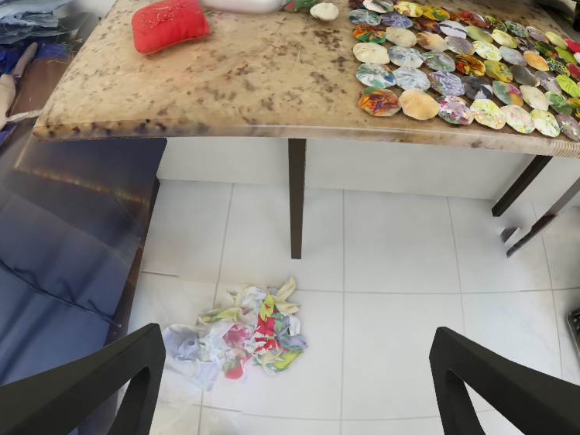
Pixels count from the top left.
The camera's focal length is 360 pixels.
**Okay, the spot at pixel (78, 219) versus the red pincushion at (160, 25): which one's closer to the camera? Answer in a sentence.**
The closer one is the red pincushion at (160, 25).

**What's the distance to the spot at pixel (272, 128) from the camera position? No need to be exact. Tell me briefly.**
Estimated at 29 centimetres.

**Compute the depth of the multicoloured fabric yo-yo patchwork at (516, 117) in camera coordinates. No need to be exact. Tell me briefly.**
Around 28 centimetres.

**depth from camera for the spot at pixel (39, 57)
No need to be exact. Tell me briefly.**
Roughly 47 centimetres.

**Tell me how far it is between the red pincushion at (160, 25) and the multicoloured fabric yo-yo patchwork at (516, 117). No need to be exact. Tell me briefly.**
Looks like 36 centimetres.

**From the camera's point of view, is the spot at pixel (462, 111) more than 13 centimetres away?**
yes

